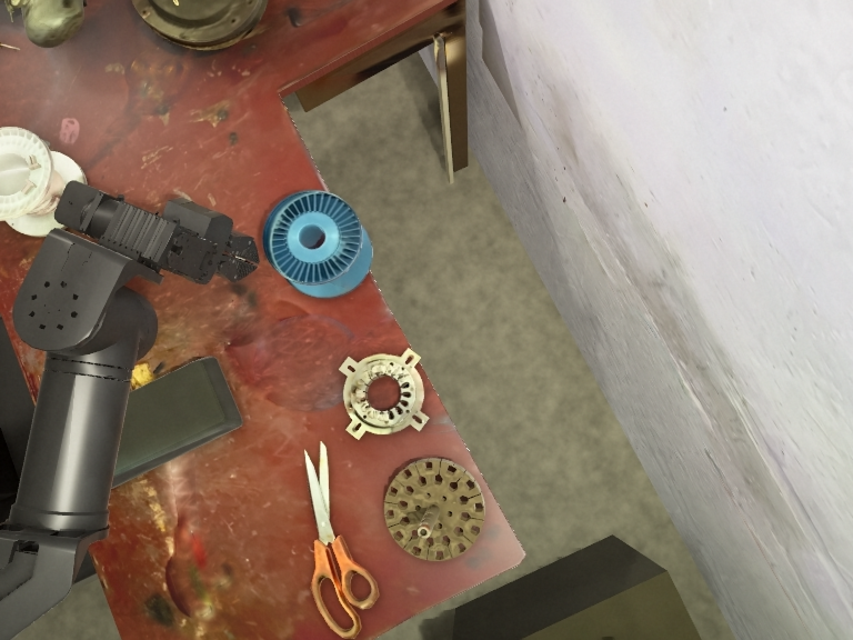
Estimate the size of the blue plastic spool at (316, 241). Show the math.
True size ≈ 16.0 cm
Edge pixels: (278, 203), (359, 284)
Size in pixels = √((359 − 278)² + (284 − 203)²) = 115 px
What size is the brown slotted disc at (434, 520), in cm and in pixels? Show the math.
True size ≈ 13.7 cm
Edge pixels: (434, 457), (434, 561)
Size in pixels = 561 − 457 = 104 px
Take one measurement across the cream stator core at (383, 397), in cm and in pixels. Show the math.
True size ≈ 11.1 cm
Edge pixels: (377, 354), (389, 434)
Size in pixels = √((389 − 377)² + (434 − 354)²) = 81 px
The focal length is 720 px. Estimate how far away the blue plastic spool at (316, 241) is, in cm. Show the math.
Distance from the camera = focal length × true size / size in pixels = 720 × 16.0 / 115 = 100.2 cm
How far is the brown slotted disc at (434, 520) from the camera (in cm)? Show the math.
Distance from the camera = focal length × true size / size in pixels = 720 × 13.7 / 104 = 94.8 cm
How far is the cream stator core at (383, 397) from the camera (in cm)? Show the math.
Distance from the camera = focal length × true size / size in pixels = 720 × 11.1 / 81 = 98.7 cm
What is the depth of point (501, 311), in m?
1.775
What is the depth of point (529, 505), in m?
1.695
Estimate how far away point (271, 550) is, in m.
0.991
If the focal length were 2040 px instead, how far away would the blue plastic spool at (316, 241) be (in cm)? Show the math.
Distance from the camera = focal length × true size / size in pixels = 2040 × 16.0 / 115 = 283.8 cm
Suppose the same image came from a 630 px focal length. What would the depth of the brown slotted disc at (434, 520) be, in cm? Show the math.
Distance from the camera = focal length × true size / size in pixels = 630 × 13.7 / 104 = 83.0 cm
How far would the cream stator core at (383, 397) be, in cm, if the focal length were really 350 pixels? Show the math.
Distance from the camera = focal length × true size / size in pixels = 350 × 11.1 / 81 = 48.0 cm
